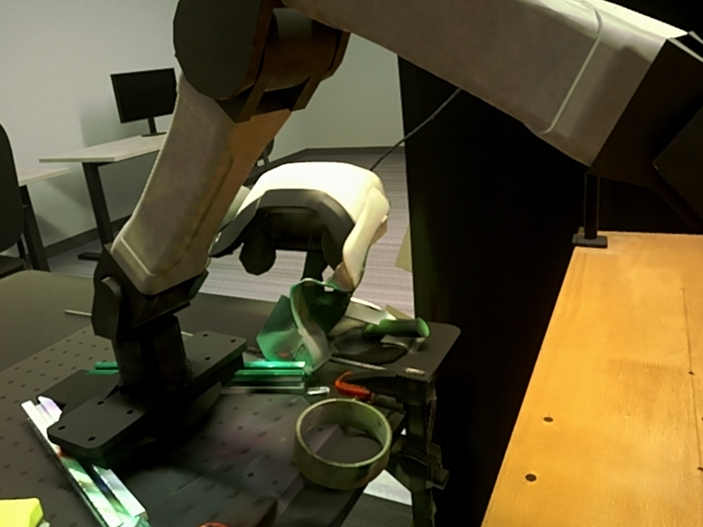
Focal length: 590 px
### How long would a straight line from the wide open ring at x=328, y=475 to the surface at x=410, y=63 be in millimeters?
My estimate is 766 mm.

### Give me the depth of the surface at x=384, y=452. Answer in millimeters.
Around 510 mm.

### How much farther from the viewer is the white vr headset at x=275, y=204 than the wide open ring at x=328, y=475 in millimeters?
by 148 mm

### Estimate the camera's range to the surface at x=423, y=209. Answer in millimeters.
1126 mm.

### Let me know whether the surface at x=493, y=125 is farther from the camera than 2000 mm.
No

